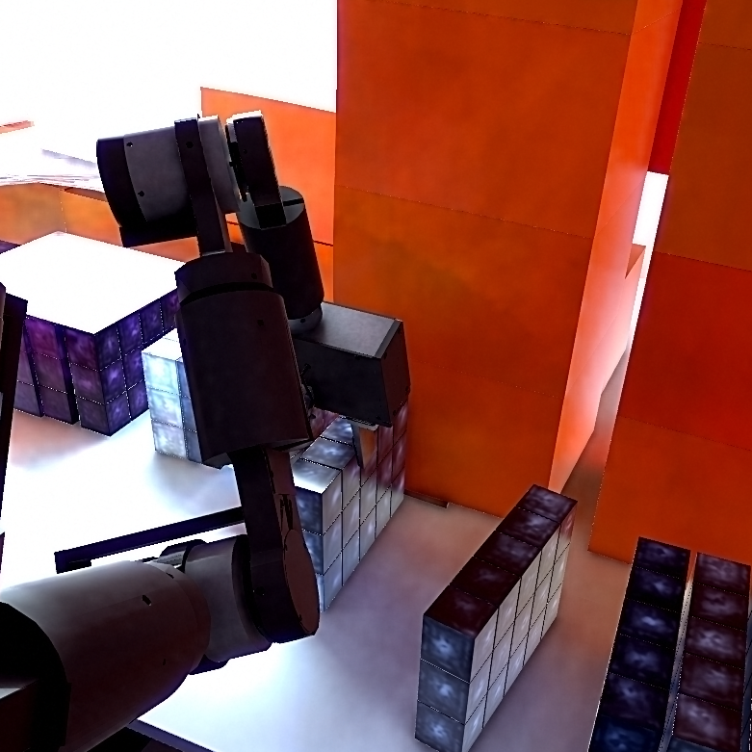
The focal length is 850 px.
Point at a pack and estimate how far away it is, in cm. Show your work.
Position in the image: (633, 673)
Opposite edges: (602, 689), (667, 705)
Span in the image = sqrt((667 - 602)^2 + (705 - 689)^2) = 67 px
Actual span: about 4.3 cm
Depth = focal length * actual span / span in the image = 850 * 4.3 / 67 = 54.6 cm
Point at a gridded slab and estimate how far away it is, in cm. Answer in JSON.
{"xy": [468, 611], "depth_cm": 62.3}
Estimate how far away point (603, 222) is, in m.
0.767
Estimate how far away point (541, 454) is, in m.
0.880
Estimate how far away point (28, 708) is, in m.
0.285
